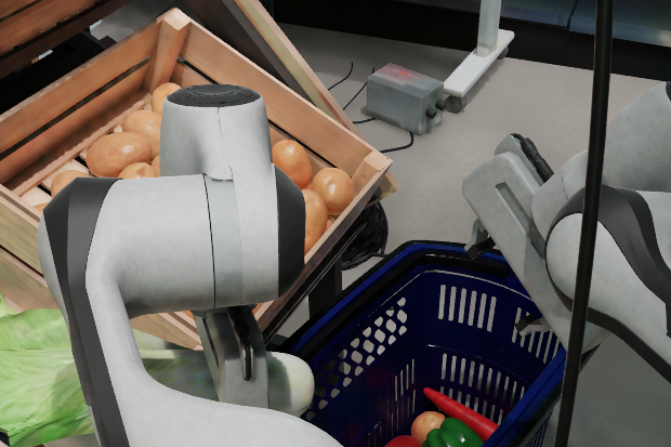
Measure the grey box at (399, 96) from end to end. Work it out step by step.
Real size ≈ 19.8 cm
Edges: (367, 85), (442, 113)
Size in pixels = sqrt((442 - 367)^2 + (113 - 85)^2) = 80 px
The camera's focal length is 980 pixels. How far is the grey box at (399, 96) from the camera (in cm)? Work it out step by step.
Distance = focal length * real size / size in pixels = 980 * 19.8 / 80 = 242.6 cm
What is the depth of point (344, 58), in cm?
272.0
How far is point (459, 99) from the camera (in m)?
2.46
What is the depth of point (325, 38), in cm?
282.0
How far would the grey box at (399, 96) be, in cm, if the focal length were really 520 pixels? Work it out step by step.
Distance = focal length * real size / size in pixels = 520 * 19.8 / 80 = 128.7 cm
